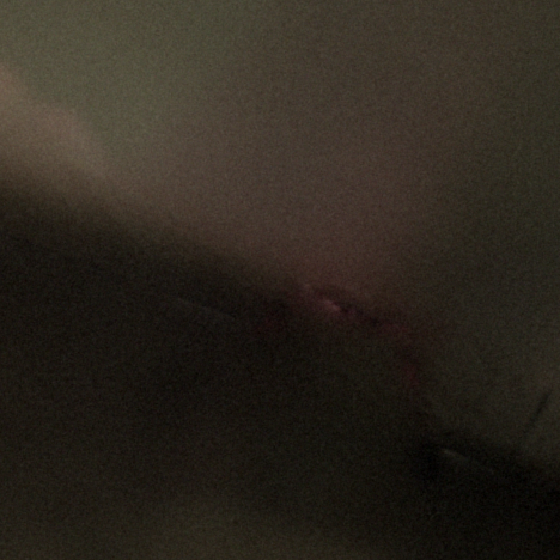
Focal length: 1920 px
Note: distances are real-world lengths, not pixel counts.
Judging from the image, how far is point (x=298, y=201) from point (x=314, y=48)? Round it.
0.2 m
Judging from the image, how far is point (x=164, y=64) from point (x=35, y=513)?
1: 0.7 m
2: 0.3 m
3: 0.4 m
1
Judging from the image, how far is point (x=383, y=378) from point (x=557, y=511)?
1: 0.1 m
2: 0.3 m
2
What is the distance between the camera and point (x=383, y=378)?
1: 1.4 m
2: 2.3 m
2
